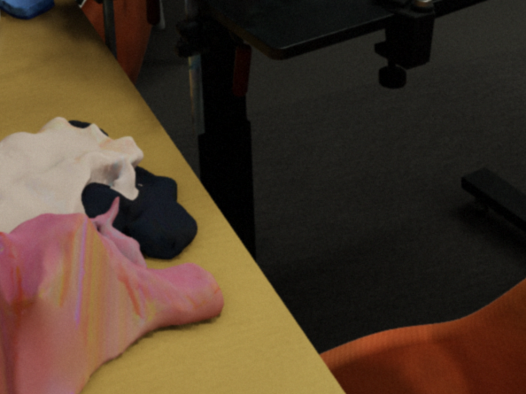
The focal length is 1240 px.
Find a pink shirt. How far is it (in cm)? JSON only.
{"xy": [61, 301], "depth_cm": 121.2}
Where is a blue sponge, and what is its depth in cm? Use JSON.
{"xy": [25, 6], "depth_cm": 192.7}
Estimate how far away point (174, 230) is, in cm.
138.7
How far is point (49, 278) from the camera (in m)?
1.21
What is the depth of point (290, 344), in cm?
124.7
